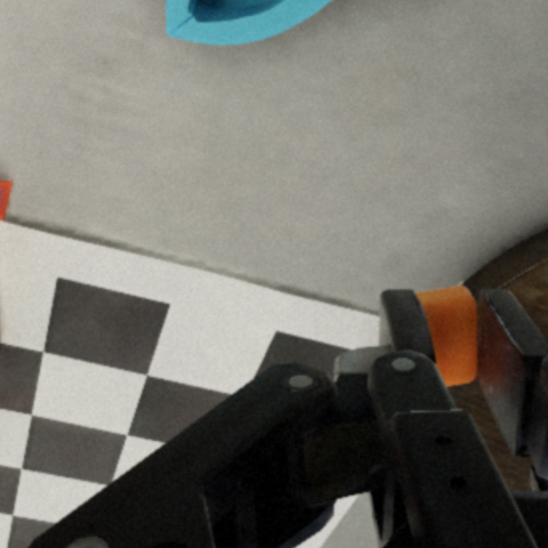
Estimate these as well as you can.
### lateral/vertical alignment correction for the blue clamp near [261, 5]
a: 4 centimetres right, 7 centimetres up
b: 4 centimetres right, 7 centimetres down
c: 4 centimetres left, 7 centimetres up
d: 4 centimetres left, 7 centimetres down
c

### Moving forward 9 centimetres along where it's aimed, does the hand stay short of the blue clamp near [261, 5]?
a: No
b: Yes
a

